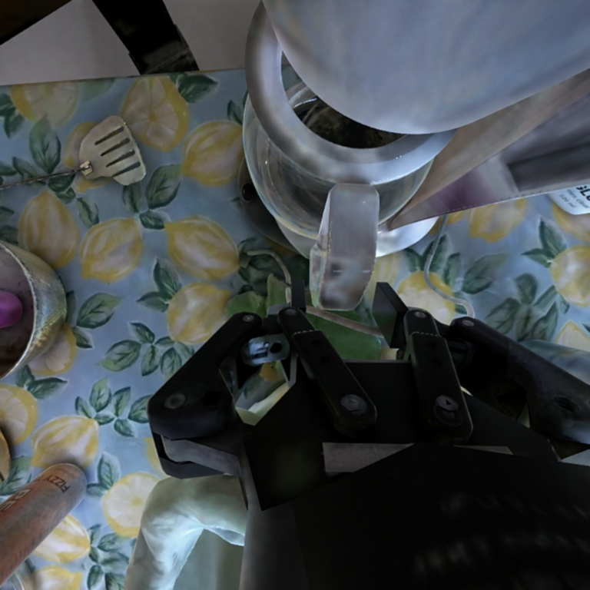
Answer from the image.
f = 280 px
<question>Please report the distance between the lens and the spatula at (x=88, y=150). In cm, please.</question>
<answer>About 30.9 cm.</answer>
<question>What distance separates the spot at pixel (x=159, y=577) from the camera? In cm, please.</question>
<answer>About 13.2 cm.</answer>
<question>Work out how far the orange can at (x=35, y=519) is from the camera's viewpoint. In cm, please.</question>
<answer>About 26.9 cm.</answer>
